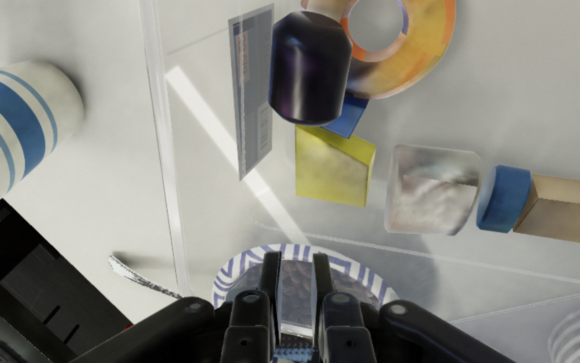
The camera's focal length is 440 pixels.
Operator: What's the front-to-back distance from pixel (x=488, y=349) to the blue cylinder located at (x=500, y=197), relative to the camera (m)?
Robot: The offset in depth of the blue cylinder located at (x=500, y=197) relative to pixel (x=488, y=349) is 0.126 m.
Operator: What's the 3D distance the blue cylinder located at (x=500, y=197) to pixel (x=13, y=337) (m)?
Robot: The Euclidean distance from the blue cylinder located at (x=500, y=197) to pixel (x=13, y=337) measures 0.560 m.
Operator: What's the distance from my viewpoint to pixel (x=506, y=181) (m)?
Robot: The depth of pixel (x=506, y=181) is 0.245 m.
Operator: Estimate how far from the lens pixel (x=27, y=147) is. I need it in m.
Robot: Pixel (x=27, y=147) has a depth from the camera of 0.265 m.
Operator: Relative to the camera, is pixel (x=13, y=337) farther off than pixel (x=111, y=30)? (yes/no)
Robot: Yes.
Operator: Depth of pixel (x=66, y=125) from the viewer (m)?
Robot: The picture puts pixel (x=66, y=125) at a depth of 0.301 m.
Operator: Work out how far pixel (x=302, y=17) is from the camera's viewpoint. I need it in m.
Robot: In this image, the depth of pixel (x=302, y=17) is roughly 0.209 m.
